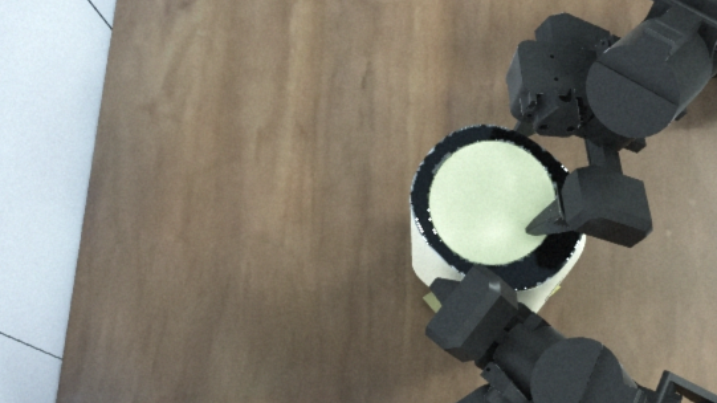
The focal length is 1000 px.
[request] please estimate depth for the spot at pixel (367, 174)
Roughly is fine. Reply in plain English.
[reply] 103 cm.
[request] distance from camera to the spot at pixel (512, 210)? Roughly is fine. Reply in plain English.
[reply] 76 cm.
[request] Which is farther from the spot the photo was taken from, the spot at pixel (619, 141) or the spot at pixel (192, 268)? Reply in plain English.
[reply] The spot at pixel (192, 268).
[request] What distance is the spot at pixel (532, 231) from the camera at? Roughly is fine. Reply in plain English.
[reply] The spot at pixel (532, 231) sits about 75 cm away.
[request] Estimate the distance that separates the spot at pixel (512, 210) and the spot at pixel (114, 231). Roughly is fine. Reply in plain English.
[reply] Looks like 47 cm.
[request] Find the distance between the spot at pixel (135, 373) and the camera. Roughly is fine. Reply in plain English.
[reply] 99 cm from the camera.
[request] depth from camera for the spot at pixel (114, 231)
Roughly is fine. Reply in plain English.
[reply] Approximately 105 cm.
